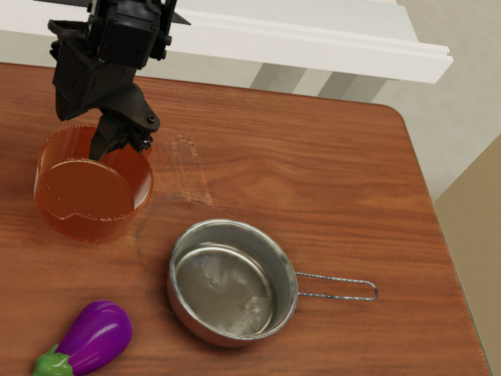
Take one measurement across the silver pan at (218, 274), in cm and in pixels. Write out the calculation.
Real size ~ 8.2 cm
Edge pixels: (239, 347), (284, 252)
Size in pixels = sqrt((284 - 239)**2 + (347 - 252)**2) = 105 px
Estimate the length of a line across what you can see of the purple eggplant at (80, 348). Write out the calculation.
Real size ~ 3.3 cm
Edge pixels: (65, 333), (100, 368)
Size in pixels = sqrt((100 - 65)**2 + (368 - 333)**2) = 49 px
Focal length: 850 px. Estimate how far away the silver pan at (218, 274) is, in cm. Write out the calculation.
Distance = focal length * real size / size in pixels = 850 * 8.2 / 105 = 66.4 cm
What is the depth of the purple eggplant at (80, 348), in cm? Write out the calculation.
Distance = focal length * real size / size in pixels = 850 * 3.3 / 49 = 57.2 cm
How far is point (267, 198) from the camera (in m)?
0.706
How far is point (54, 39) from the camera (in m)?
1.691
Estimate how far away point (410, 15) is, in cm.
213.2
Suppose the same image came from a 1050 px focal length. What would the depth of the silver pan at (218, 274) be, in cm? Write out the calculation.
Distance = focal length * real size / size in pixels = 1050 * 8.2 / 105 = 82.0 cm
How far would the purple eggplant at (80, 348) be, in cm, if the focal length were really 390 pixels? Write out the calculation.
Distance = focal length * real size / size in pixels = 390 * 3.3 / 49 = 26.3 cm
